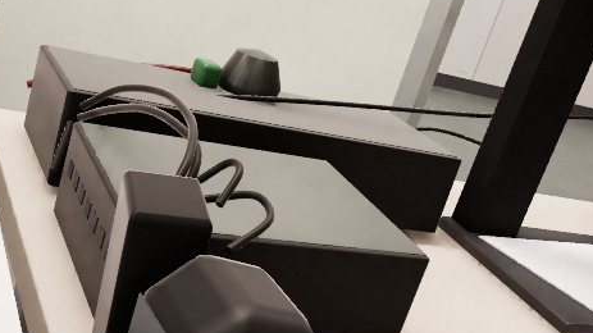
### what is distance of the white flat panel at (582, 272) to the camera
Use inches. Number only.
26.2

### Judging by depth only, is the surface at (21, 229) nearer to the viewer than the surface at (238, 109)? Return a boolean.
True

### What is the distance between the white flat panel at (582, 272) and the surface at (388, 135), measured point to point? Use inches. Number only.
7.2

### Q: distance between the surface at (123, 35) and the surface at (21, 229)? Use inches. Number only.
29.7

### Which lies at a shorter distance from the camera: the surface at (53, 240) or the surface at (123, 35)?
surface at (53, 240)

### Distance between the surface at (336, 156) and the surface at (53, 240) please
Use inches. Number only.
8.4

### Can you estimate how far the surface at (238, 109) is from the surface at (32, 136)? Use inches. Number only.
5.5

